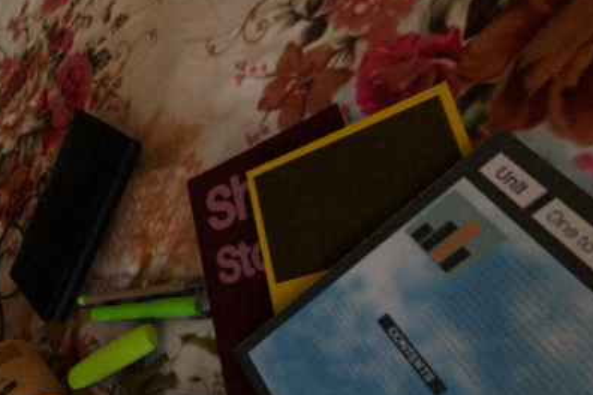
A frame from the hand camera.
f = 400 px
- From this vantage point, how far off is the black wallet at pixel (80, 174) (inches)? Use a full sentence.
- The camera sees the black wallet at pixel (80, 174) at a depth of 14.4 inches.
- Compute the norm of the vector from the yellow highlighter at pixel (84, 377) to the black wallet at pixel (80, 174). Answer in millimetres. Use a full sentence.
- As the crow flies, the yellow highlighter at pixel (84, 377) to the black wallet at pixel (80, 174) is 181 millimetres.
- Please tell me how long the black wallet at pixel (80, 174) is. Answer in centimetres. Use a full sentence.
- The estimated length of the black wallet at pixel (80, 174) is 18.8 centimetres.
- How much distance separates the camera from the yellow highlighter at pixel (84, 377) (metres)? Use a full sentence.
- The yellow highlighter at pixel (84, 377) has a depth from the camera of 0.338 metres.
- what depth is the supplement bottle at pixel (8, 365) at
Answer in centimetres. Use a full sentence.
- The depth of the supplement bottle at pixel (8, 365) is 35.4 centimetres.
